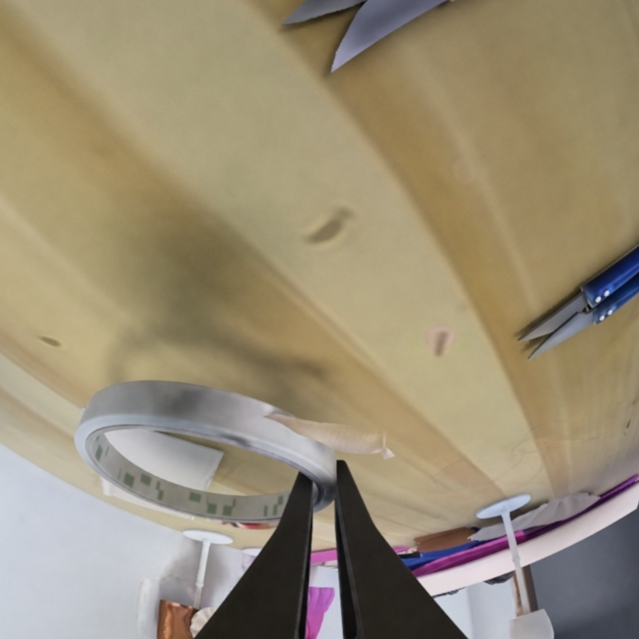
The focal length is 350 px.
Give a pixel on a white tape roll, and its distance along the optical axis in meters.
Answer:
[229,419], 0.079 meters

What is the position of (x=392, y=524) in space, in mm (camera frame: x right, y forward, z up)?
(76, 319, -215)

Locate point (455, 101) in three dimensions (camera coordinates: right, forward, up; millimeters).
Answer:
(36, 75, 57)

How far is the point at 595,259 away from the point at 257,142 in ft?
0.422

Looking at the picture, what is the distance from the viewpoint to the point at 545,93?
0.229 ft

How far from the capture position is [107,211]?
0.307 ft

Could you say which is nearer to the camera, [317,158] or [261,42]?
[261,42]

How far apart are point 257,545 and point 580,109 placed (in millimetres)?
503

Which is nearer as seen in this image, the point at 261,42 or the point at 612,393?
the point at 261,42

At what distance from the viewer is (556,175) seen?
0.086 meters

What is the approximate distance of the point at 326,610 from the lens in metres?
0.404

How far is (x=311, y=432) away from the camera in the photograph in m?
0.091

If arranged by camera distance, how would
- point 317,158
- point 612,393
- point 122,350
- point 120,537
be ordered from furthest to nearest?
point 120,537 → point 612,393 → point 122,350 → point 317,158

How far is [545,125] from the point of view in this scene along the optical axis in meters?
0.076

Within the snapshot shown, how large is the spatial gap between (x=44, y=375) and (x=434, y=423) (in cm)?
21.7

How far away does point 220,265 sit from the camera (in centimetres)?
10.9

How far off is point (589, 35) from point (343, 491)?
0.152 m

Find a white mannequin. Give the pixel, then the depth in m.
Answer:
(530, 629), 0.188 m

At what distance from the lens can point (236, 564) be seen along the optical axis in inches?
15.97

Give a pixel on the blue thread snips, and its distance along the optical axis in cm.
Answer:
(637, 268), 9.8 cm
